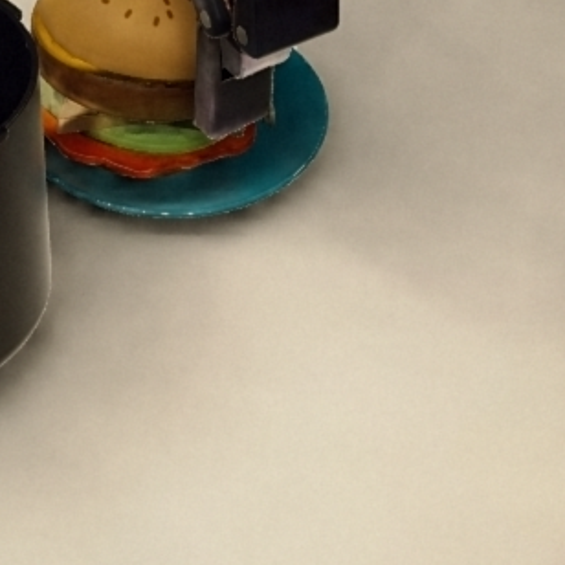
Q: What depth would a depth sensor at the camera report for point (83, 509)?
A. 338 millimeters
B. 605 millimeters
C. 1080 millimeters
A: B
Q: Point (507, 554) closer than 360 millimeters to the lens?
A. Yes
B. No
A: B
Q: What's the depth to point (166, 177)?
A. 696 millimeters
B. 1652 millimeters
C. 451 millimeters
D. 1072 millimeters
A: A
